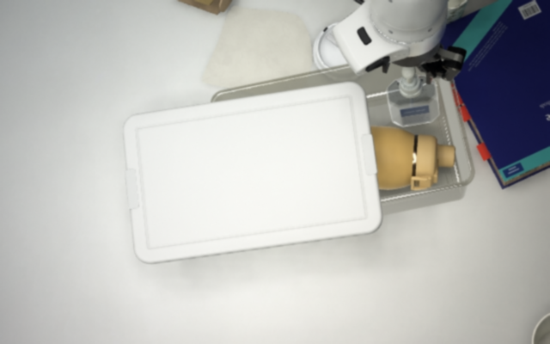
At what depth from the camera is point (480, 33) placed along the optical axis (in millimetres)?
1755

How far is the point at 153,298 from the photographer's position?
1754 mm

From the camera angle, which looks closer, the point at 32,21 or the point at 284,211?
the point at 284,211

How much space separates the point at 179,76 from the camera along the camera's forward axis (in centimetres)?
183.3

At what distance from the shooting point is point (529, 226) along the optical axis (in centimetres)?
172.4

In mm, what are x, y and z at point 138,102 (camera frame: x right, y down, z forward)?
(-198, -100, 1830)

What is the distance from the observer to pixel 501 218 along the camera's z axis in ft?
5.68

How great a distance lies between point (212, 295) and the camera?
174.6 centimetres

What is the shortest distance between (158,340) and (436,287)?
15.27 inches

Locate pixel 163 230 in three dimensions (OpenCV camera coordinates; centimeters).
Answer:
(-14.6, 7.6, 165.5)

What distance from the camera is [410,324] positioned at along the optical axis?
1708 mm

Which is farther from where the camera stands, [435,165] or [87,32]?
[87,32]

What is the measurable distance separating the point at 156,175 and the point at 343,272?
0.29 metres

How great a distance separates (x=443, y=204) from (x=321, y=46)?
28.5cm

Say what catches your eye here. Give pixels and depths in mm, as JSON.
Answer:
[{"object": "white container lid", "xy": [181, 171], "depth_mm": 1667}, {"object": "transparent bottle", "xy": [406, 107], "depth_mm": 1689}]

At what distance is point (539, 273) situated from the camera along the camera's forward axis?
170.7 centimetres

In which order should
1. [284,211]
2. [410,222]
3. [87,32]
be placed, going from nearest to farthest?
[284,211] → [410,222] → [87,32]

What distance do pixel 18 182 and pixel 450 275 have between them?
63.0cm
